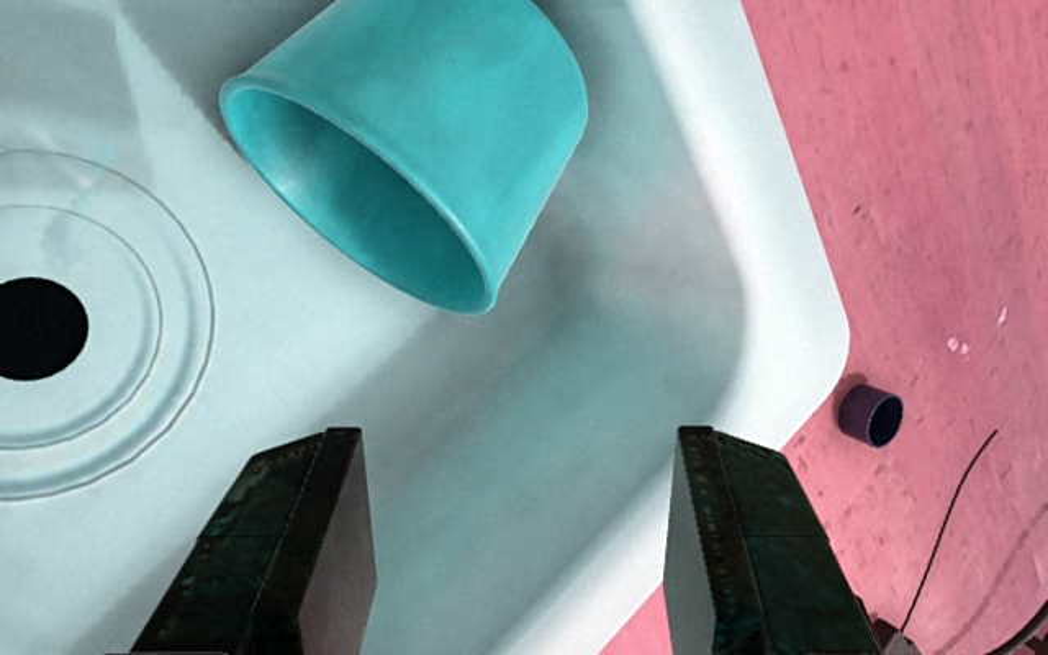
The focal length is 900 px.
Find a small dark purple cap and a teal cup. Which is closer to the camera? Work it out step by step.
Small dark purple cap: pixel (881, 408), depth ≈ 35.4 cm
Teal cup: pixel (405, 126), depth ≈ 14.0 cm
Compare the depths: 14.0 < 35.4
Closer: teal cup
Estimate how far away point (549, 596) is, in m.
0.178
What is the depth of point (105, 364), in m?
0.180
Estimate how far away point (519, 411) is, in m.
0.216
